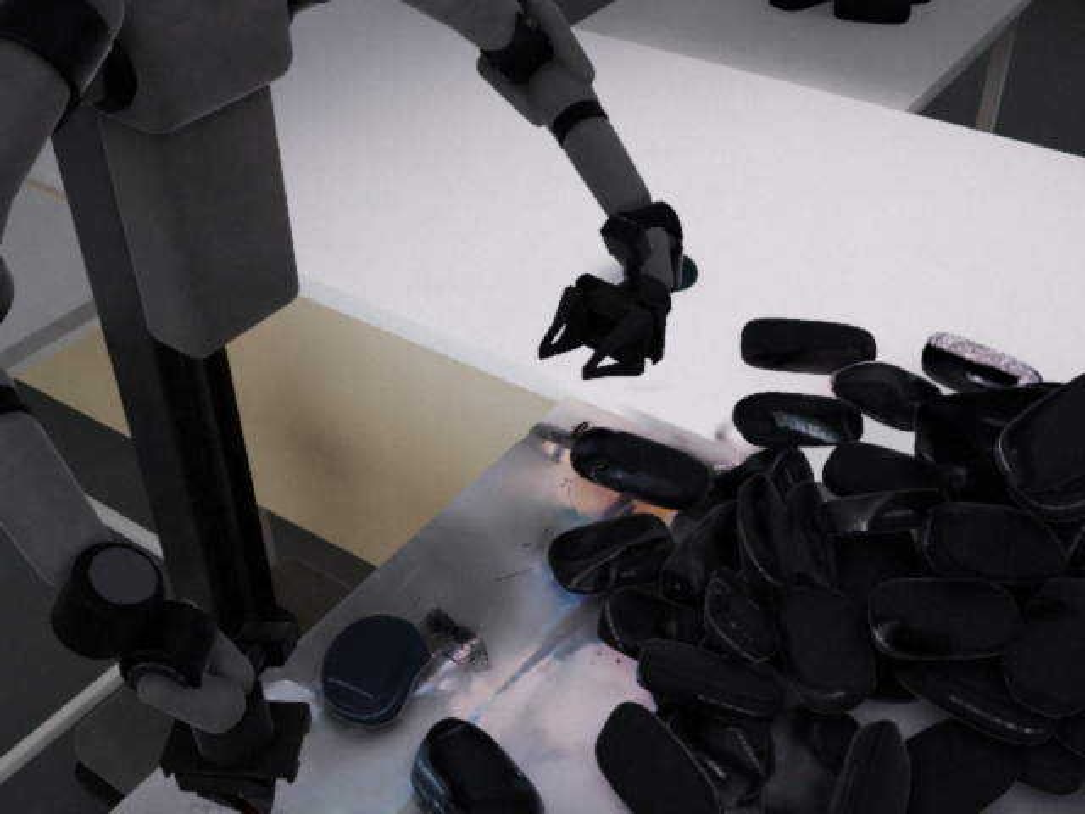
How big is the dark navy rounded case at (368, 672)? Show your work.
Physical size ≈ 11.3 cm
Edges: (343, 719), (399, 615)
Size in the image = √((399 − 343)² + (719 − 615)²) = 118 px
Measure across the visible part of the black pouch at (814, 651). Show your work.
Physical size ≈ 8.1 cm
Edges: (783, 660), (867, 637)
Size in the image = √((867 − 783)² + (660 − 637)²) = 87 px
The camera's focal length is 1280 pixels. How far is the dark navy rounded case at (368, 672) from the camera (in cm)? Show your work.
Distance = focal length × physical size / size in the image = 1280 × 11.3 / 118 = 122.6 cm
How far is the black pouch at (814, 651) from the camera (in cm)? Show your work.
Distance = focal length × physical size / size in the image = 1280 × 8.1 / 87 = 119.2 cm
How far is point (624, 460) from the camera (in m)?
1.378
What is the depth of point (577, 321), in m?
1.269
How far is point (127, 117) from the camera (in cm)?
120.4
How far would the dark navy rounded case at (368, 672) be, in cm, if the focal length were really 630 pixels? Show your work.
Distance = focal length × physical size / size in the image = 630 × 11.3 / 118 = 60.3 cm
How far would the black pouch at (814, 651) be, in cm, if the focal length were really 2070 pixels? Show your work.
Distance = focal length × physical size / size in the image = 2070 × 8.1 / 87 = 192.7 cm
